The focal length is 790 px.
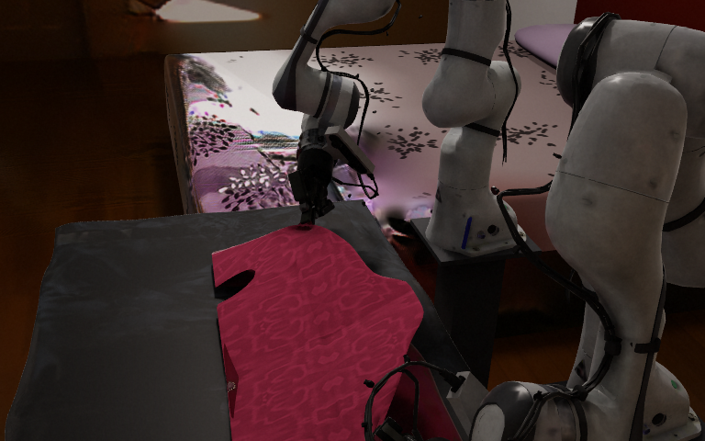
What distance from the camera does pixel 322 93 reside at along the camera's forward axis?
5.279 ft

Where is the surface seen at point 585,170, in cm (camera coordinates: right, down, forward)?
(21.6, -4.6, 73.4)

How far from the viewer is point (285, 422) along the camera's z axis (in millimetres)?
1153

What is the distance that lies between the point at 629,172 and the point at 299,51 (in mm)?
978

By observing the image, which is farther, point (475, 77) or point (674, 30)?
point (475, 77)

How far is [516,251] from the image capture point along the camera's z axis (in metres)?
0.788

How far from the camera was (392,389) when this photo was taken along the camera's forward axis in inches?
42.90

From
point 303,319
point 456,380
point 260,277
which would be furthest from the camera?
point 260,277

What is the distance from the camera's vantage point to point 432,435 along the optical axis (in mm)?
1207

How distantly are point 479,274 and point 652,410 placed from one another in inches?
24.82

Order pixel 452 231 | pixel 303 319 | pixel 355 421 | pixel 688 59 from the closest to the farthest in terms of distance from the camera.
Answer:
pixel 688 59 < pixel 355 421 < pixel 303 319 < pixel 452 231

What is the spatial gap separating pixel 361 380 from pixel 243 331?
0.316m

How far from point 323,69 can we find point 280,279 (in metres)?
0.465

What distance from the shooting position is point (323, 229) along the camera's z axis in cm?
149.5

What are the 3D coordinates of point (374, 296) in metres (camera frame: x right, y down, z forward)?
(0.037, 0.126, 1.313)

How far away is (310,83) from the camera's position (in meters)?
1.604

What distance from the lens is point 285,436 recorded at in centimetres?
112.6

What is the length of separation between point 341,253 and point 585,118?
728 millimetres

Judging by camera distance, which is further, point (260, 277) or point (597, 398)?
point (260, 277)

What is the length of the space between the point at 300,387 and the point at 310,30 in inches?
28.41

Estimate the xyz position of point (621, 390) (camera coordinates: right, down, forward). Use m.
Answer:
(0.276, 0.173, 0.808)

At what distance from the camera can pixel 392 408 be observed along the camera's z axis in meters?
1.260

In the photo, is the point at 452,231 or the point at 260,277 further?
the point at 452,231
